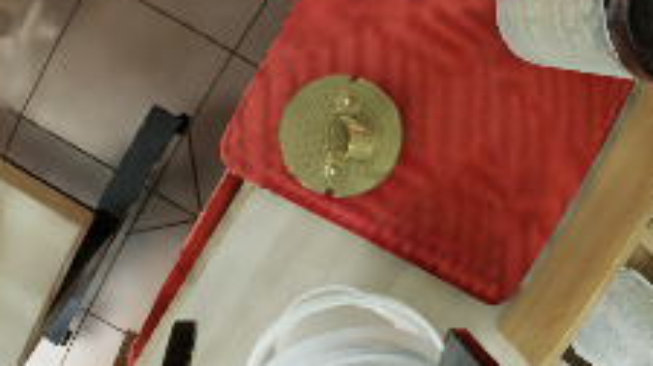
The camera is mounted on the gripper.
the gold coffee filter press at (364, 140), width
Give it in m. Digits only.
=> 0.060
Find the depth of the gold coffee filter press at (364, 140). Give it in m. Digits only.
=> 0.209
